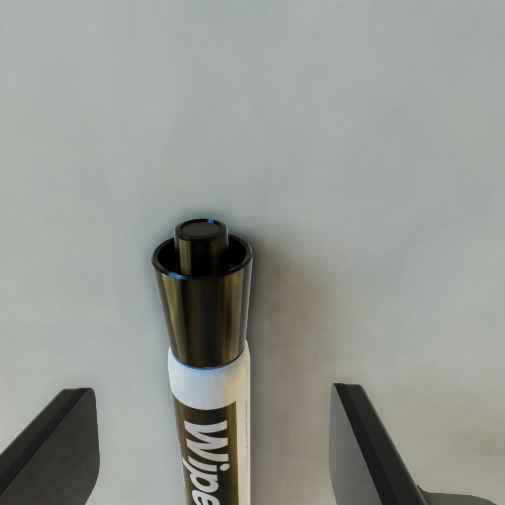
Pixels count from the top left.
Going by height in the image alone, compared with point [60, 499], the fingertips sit higher.
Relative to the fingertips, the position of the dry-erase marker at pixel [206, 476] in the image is lower.
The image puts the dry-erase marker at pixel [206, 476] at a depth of 9.4 cm.
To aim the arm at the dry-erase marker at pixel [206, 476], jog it 0.3 cm to the left and 1.8 cm down.
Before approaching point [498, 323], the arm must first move 7.0 cm to the right and 1.8 cm up.
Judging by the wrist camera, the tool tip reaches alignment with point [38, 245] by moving up.
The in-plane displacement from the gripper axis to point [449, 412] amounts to 6.4 cm to the right and 1.2 cm down.
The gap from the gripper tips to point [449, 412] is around 7.0 cm.
